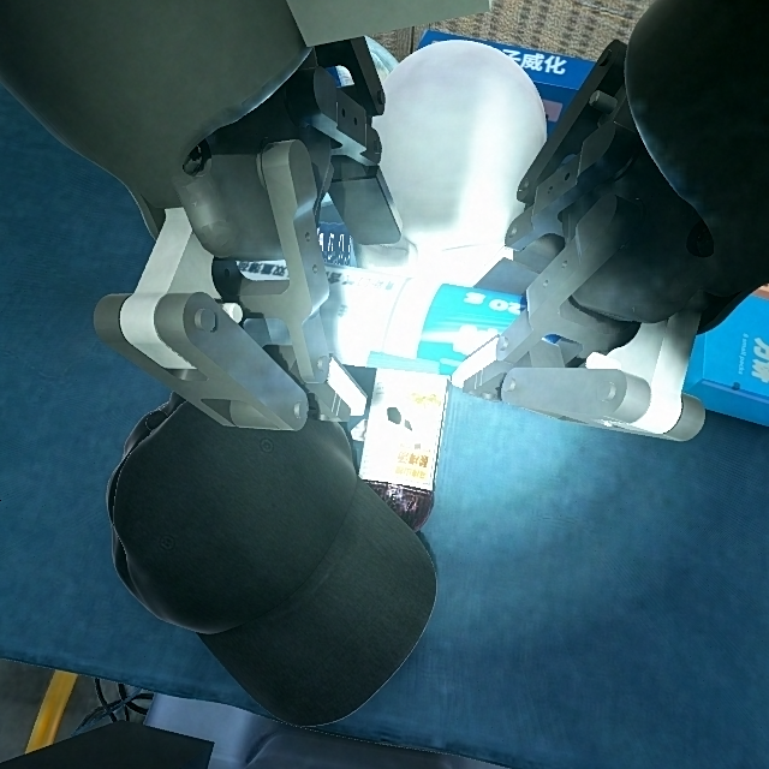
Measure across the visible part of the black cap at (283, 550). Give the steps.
True span ≈ 23.4 cm
Opposite edges: (136, 425), (408, 657)
Apparent span = √((408 - 136)² + (657 - 425)²) = 358 px
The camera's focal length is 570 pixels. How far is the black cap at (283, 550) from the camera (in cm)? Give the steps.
Depth = focal length · true span / apparent span = 570 · 23.4 / 358 = 37.3 cm
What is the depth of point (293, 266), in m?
0.152
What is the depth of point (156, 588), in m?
0.357
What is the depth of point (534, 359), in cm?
18.8
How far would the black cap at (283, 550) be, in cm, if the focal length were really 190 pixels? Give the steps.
Depth = focal length · true span / apparent span = 190 · 23.4 / 358 = 12.4 cm
